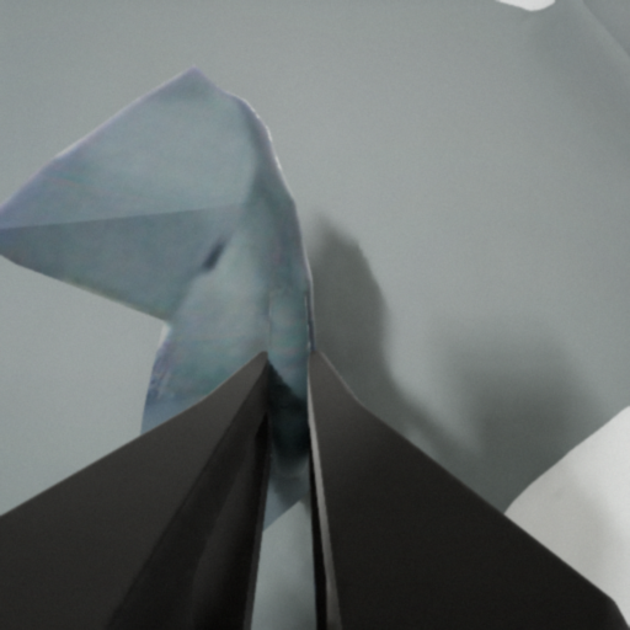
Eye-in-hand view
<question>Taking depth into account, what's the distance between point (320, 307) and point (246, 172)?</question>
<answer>0.089 m</answer>
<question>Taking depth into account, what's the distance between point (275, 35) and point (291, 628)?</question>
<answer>0.256 m</answer>
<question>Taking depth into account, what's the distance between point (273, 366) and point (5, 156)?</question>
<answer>0.188 m</answer>
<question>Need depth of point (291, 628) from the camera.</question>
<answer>0.145 m</answer>
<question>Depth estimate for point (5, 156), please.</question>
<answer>0.194 m</answer>
